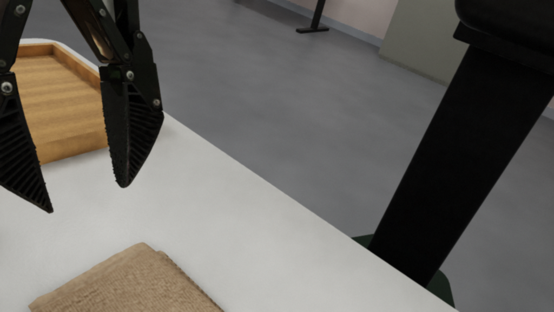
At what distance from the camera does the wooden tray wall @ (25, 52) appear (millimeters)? 566
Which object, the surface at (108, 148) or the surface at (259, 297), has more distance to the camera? surface at (108, 148)
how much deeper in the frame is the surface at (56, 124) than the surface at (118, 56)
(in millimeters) 221
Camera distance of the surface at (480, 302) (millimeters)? 1508
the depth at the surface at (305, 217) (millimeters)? 425
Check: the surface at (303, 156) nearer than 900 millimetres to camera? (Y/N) N
